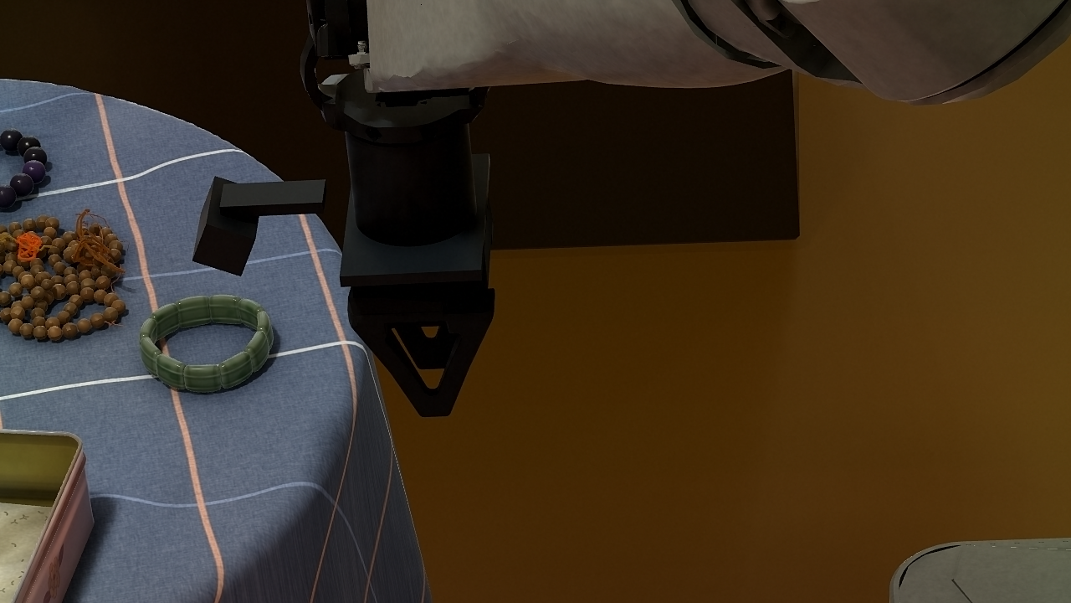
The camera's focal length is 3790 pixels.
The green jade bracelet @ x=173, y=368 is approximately 0.07 meters in width.
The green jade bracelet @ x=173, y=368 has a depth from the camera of 1.94 meters.
